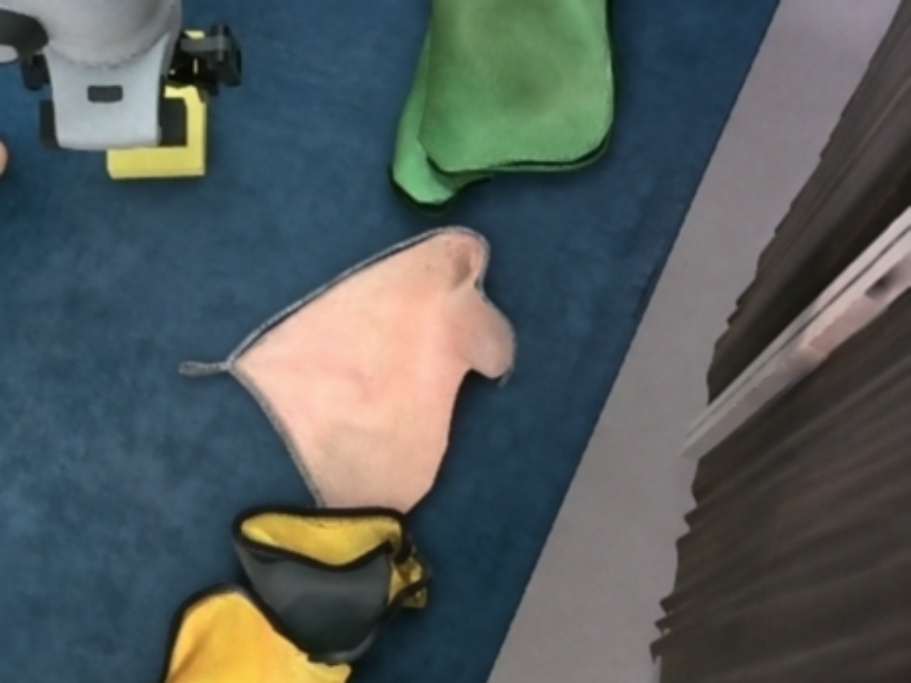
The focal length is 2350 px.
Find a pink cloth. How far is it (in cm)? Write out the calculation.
Location: (394, 335)
Edges: (322, 286), (433, 482)
Size in the image = sqrt((433 - 322)^2 + (482 - 286)^2) = 225 px
Real size: about 16.0 cm
Distance = focal length * real size / size in the image = 2350 * 16.0 / 225 = 167.1 cm
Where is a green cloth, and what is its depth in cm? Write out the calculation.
Location: (528, 59)
Edges: (403, 108), (614, 108)
Size in the image = 614 - 403 = 211 px
Real size: about 14.7 cm
Distance = focal length * real size / size in the image = 2350 * 14.7 / 211 = 163.7 cm
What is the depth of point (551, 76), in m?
1.637
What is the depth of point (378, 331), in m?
1.619
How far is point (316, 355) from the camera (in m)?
1.633
